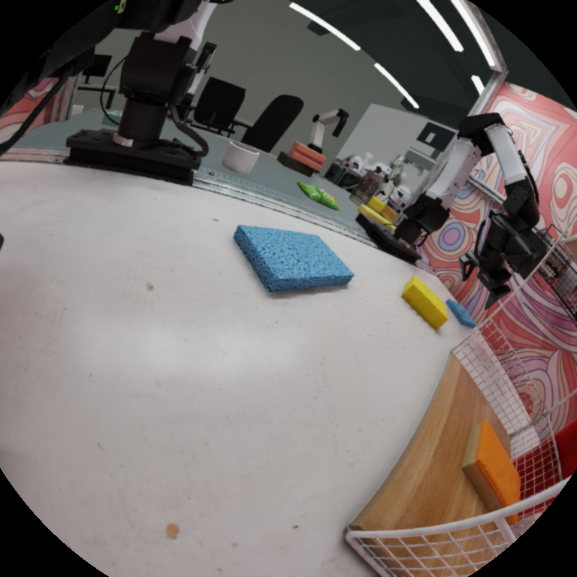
**The orange sponge located at (x=486, y=462) — depth? Use inches. Return JSON.**
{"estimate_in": 4.1}

**Which has more distance from the camera: the blue cleaning sponge located at (x=282, y=254) or the green snack bag located at (x=310, y=192)? Return JSON.**
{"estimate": "green snack bag"}

**If I'm looking through this camera, how far away is the surface at (x=235, y=335)? Use inches. Return JSON.**
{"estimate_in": 5.6}

**In three-dimensional space, how far apart are the surface at (x=310, y=463) and the white cup located at (x=242, y=164)? Use inches. Return JSON.**
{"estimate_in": 17.3}

**Is the camera closer to the white cup located at (x=242, y=164) than to the yellow cleaning sponge located at (x=416, y=297)? Return JSON.**
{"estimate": false}

**What's the length of the vector from the green snack bag located at (x=310, y=192) to the surface at (x=186, y=400)? Use inches. Return JSON.**
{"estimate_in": 18.3}

**How far apart are the brownish cylindrical container located at (x=370, y=179) and the white wire shelf located at (x=442, y=499) in real space, point to point? Use inches. Return JSON.**
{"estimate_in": 34.7}

**What's the range from the camera to the brownish cylindrical container located at (x=370, y=179)? Use inches. Return JSON.**
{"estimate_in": 29.7}

